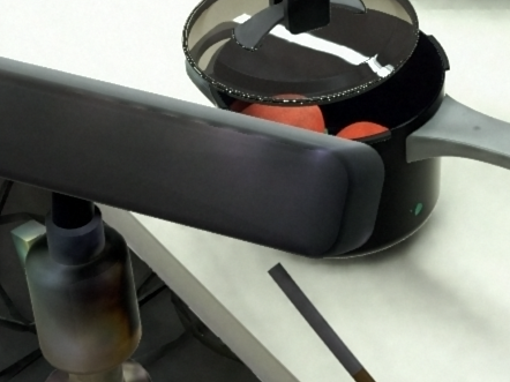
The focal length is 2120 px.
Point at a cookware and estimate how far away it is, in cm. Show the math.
Pixel: (256, 46)
Opposite edges: (181, 36), (417, 39)
Size in the image = sqrt((417 - 181)^2 + (39 - 36)^2) = 236 px
Real size ≈ 11.2 cm
Distance = focal length * real size / size in the image = 2120 * 11.2 / 236 = 100.6 cm
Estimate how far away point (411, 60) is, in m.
1.076
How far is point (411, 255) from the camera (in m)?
1.046
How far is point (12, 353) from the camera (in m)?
2.082
